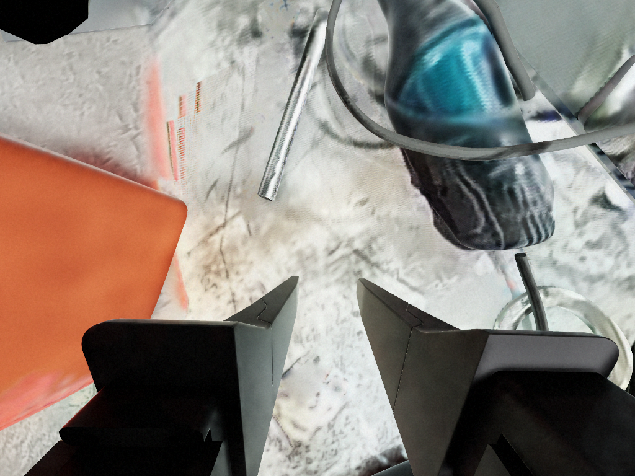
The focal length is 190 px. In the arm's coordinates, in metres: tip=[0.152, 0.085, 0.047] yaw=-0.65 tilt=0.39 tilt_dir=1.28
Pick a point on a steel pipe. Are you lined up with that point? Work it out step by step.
Steel pipe: pixel (316, 49)
Going straight down, the gripper lands at: (333, 270)
Gap right in the image ≈ -0.029 m
Gap up in the image ≈ 0.269 m
Image right, in the arm's axes = (cos(yaw), sin(yaw)) = (cos(-0.65), sin(-0.65)) = (0.796, -0.605)
Image up, in the arm's axes = (-sin(yaw), cos(yaw)) = (0.605, 0.796)
Move = gap right · image right + gap up · image up = -0.029 · (0.796, -0.605) + 0.269 · (0.605, 0.796) = (0.140, 0.232) m
New position = tip + move = (0.152, 0.085) + (0.140, 0.232) = (0.292, 0.317) m
Length of the move = √(0.140² + 0.232²) = 0.271 m
Lined up (within 0.02 m)? 0.271 ≥ 0.02, so no
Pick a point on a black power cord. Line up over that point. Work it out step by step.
Black power cord: pixel (538, 307)
Going straight down, the gripper lands at: (333, 270)
Gap right in the image ≈ 0.198 m
Gap up in the image ≈ -0.024 m
Image right, in the arm's axes = (cos(yaw), sin(yaw)) = (cos(-0.65), sin(-0.65)) = (0.796, -0.605)
Image up, in the arm's axes = (-sin(yaw), cos(yaw)) = (0.605, 0.796)
Move = gap right · image right + gap up · image up = 0.198 · (0.796, -0.605) + (-0.024) · (0.605, 0.796) = (0.143, -0.139) m
New position = tip + move = (0.152, 0.085) + (0.143, -0.139) = (0.295, -0.054) m
Length of the move = √(0.143² + (-0.139)²) = 0.199 m
Lined up before the move (within 0.02 m)? 0.199 ≥ 0.02, so no
